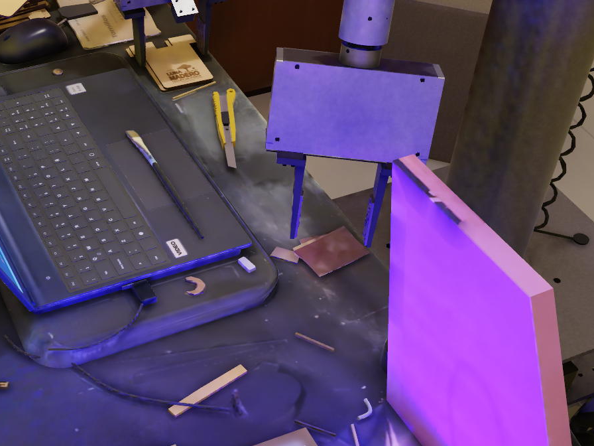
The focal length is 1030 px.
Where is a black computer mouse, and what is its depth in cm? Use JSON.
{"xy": [30, 48], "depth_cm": 133.4}
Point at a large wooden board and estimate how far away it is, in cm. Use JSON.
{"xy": [469, 287], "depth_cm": 79.0}
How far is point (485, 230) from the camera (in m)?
0.78
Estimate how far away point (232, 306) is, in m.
1.04
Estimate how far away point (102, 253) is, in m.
1.05
